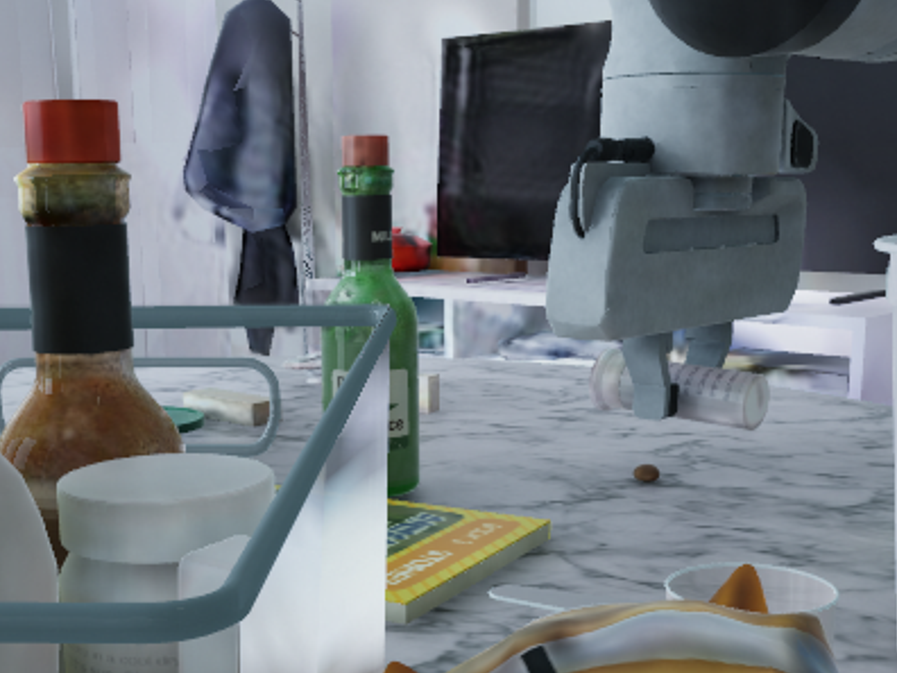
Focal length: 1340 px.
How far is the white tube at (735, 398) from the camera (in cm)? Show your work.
True size ≈ 4.4 cm
Edges: (679, 391), (767, 403)
Size in pixels = √((767 - 679)² + (403 - 391)²) = 89 px
Distance = focal length × true size / size in pixels = 1340 × 4.4 / 89 = 66.2 cm
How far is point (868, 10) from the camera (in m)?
0.53
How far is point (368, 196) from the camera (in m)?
0.65
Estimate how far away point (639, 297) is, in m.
0.62
